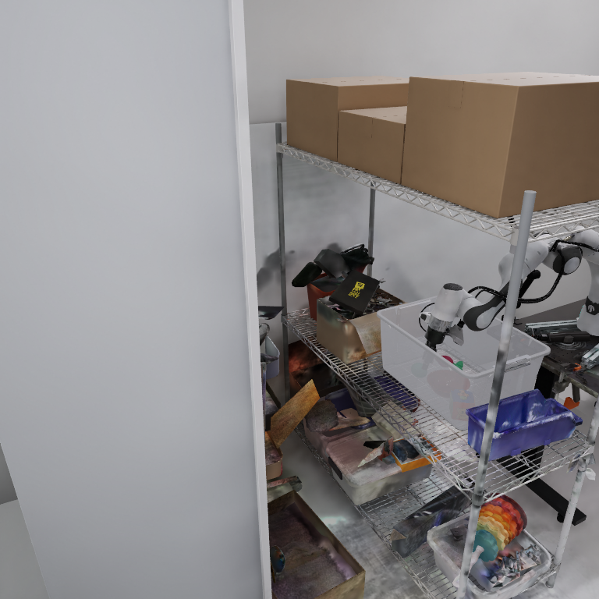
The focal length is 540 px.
In this photo, does the black box located at [362, 289] lie less than 3 meters from the point the shot was taken from? (Y/N) -> Y
Depth-wise, which is further back, the spot at [463, 28] or the carton located at [325, 101]? -> Comparing how far the spot at [463, 28] and the carton located at [325, 101] are from the camera, the farther is the spot at [463, 28].
From this vantage point, how far off is the spot at [434, 104]? -> In camera coordinates, the spot at [434, 104] has a depth of 1.5 meters.
